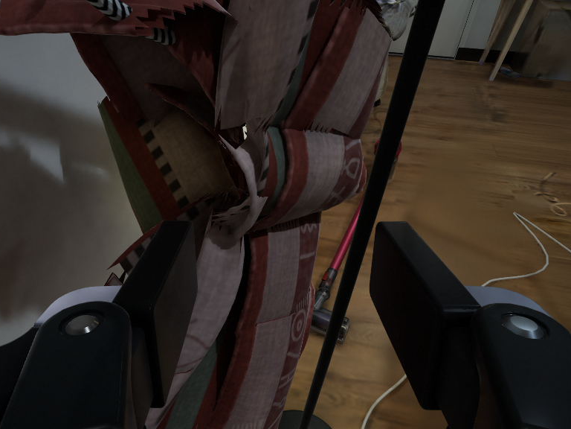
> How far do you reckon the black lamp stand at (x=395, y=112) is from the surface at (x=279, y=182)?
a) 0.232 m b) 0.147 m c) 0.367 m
a)
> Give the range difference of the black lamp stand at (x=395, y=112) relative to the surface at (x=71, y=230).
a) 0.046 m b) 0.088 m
b)
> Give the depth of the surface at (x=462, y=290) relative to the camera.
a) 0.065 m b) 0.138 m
a)
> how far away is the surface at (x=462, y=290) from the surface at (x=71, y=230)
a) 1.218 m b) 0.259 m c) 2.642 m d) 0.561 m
b)
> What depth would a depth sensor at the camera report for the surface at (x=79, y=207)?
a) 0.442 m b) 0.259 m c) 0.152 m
b)
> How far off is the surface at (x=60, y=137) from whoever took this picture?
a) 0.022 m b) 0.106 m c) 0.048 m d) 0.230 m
d)
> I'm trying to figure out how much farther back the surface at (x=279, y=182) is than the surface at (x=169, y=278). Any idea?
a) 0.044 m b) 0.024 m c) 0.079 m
c)
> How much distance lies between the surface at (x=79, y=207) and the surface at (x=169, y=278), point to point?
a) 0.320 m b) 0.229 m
b)
